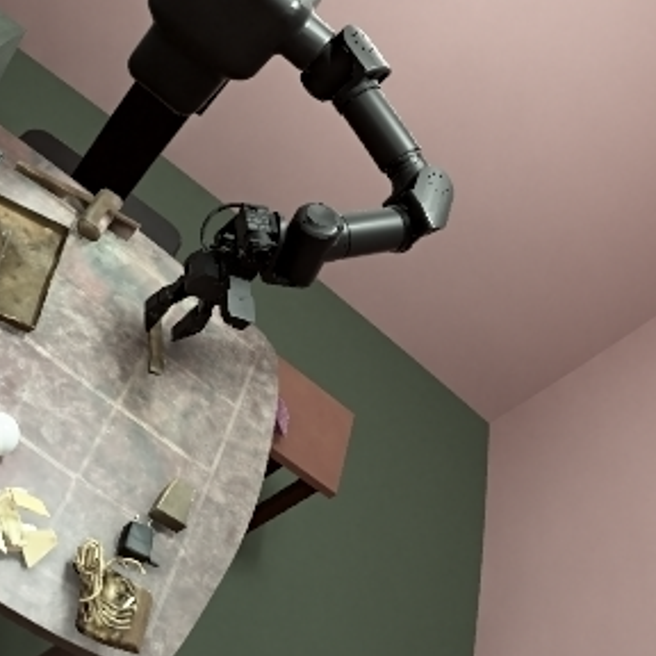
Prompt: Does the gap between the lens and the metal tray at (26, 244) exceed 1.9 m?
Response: nope

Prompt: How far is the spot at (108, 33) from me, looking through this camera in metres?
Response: 2.60

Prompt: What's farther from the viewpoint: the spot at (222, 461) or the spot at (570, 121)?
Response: spot at (570, 121)

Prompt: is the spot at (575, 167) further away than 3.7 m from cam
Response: nope

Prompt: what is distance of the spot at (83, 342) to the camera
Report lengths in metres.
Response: 1.14

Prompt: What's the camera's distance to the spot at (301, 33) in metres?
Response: 1.28

